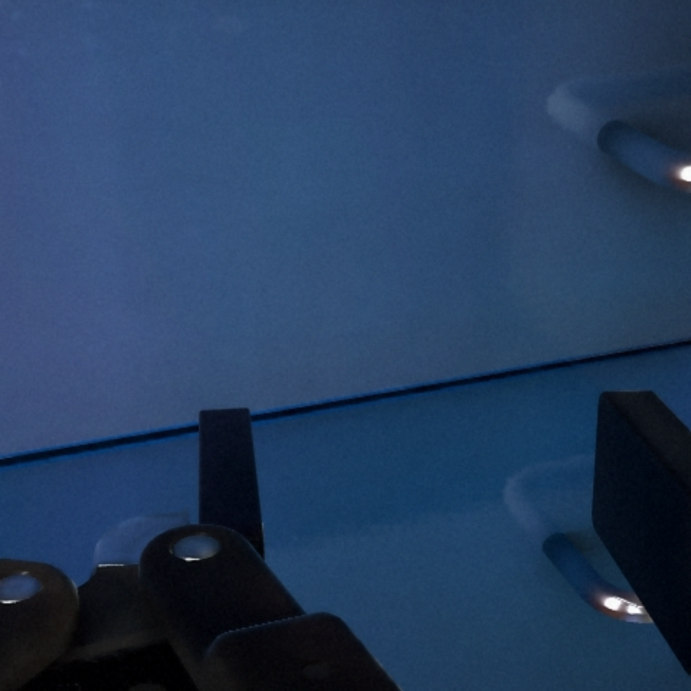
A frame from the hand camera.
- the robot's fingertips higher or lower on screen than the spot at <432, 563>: Higher
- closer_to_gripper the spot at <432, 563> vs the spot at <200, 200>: The spot at <200, 200>
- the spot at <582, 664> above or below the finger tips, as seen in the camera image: Below
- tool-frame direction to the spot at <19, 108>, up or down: Up
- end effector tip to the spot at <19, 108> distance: 0.092 m
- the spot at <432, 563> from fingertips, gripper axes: Right by 0.026 m / down by 0.074 m / forward by 0.099 m
